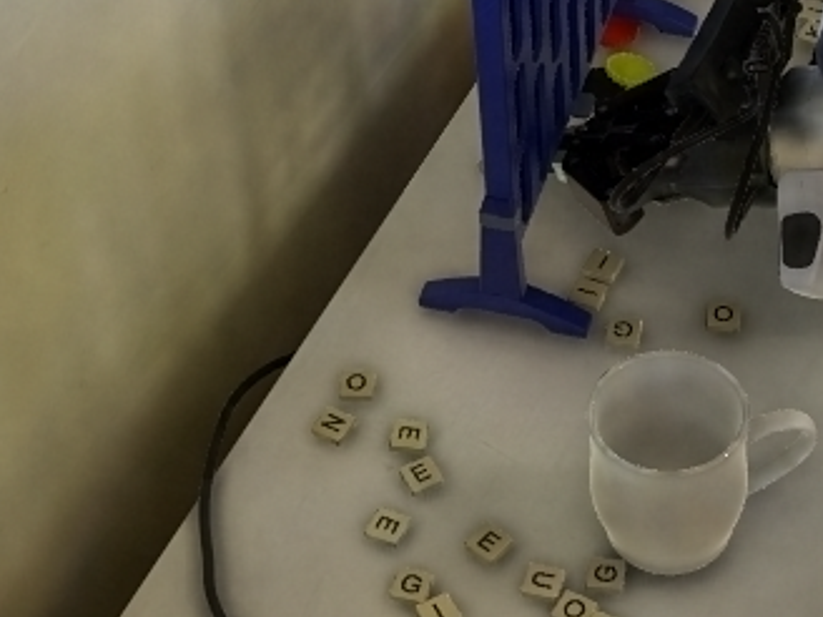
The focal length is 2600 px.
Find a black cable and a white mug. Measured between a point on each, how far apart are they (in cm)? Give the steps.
Black cable: at (252, 379), depth ≈ 148.4 cm
White mug: at (693, 487), depth ≈ 129.6 cm
Offset in the image plane ≈ 23.1 cm
Depth offset = 148.4 - 129.6 = 18.8 cm
Straight-line distance = sqrt(offset in the image plane^2 + depth offset^2) = sqrt(23.1^2 + 18.8^2) = 29.8 cm
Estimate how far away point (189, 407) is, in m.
1.552
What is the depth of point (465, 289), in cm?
149.6
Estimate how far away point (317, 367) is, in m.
1.487
